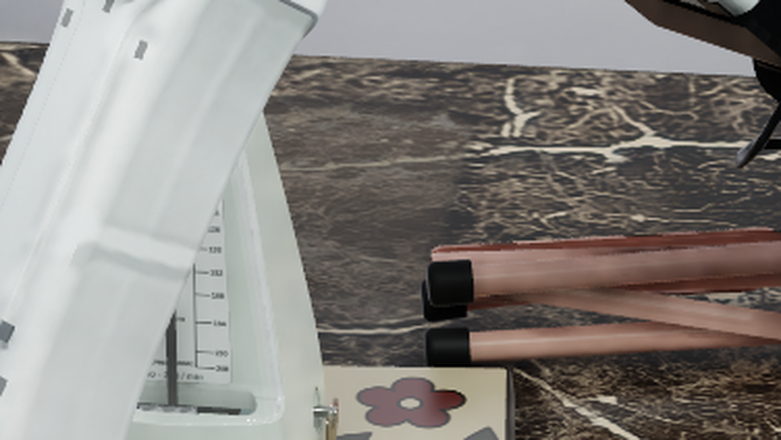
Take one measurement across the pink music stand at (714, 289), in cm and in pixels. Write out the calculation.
Physical size: about 5.0 cm
Opposite edges: (711, 230), (718, 348)
Size in the image = sqrt((718 - 711)^2 + (348 - 230)^2) = 118 px
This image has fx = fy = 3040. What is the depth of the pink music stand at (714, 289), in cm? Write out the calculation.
Depth = focal length * physical size / size in the image = 3040 * 5.0 / 118 = 128.8 cm
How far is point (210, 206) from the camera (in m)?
0.873
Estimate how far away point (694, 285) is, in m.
1.257
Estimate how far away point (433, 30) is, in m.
1.595
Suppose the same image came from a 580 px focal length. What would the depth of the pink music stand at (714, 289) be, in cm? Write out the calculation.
Depth = focal length * physical size / size in the image = 580 * 5.0 / 118 = 24.6 cm
